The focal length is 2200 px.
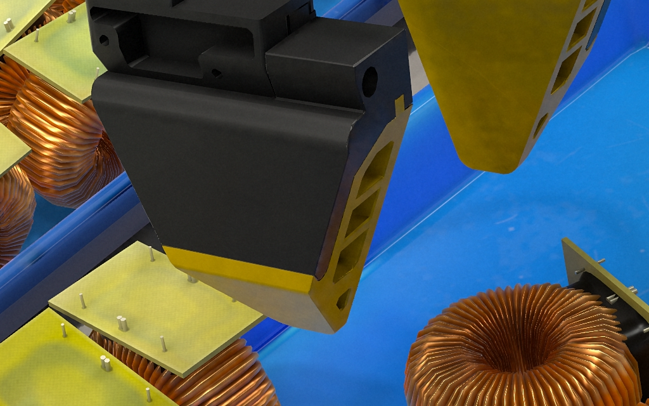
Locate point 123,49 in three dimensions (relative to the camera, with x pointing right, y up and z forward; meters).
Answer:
(-0.040, 0.030, 0.435)

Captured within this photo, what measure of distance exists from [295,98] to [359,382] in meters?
0.183

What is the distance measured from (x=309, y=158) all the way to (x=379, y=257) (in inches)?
8.48

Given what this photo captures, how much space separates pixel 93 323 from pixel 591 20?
0.459ft

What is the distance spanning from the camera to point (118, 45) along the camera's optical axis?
0.433 m

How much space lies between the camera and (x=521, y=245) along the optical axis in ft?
2.044

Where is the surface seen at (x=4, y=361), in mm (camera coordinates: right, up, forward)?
(-76, -38, 524)

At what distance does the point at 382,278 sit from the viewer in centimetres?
62.0

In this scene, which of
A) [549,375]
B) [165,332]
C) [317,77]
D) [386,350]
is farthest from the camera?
[386,350]

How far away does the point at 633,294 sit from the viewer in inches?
20.09

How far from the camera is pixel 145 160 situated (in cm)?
43.7

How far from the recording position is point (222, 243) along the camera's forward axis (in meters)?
0.436

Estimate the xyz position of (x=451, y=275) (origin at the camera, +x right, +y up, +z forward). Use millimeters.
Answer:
(36, -20, 617)

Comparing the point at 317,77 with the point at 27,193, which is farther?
the point at 27,193

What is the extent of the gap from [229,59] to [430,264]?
0.212 meters

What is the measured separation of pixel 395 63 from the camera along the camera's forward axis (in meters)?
0.419

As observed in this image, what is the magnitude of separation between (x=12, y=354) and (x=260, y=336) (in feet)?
0.322

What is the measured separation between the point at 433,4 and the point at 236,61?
112 millimetres

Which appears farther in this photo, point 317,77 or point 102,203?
point 102,203

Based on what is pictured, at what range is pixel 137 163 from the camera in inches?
17.25

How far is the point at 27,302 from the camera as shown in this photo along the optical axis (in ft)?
2.047

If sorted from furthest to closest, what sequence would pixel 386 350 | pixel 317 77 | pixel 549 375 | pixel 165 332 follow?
1. pixel 386 350
2. pixel 165 332
3. pixel 549 375
4. pixel 317 77

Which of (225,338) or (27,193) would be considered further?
(27,193)
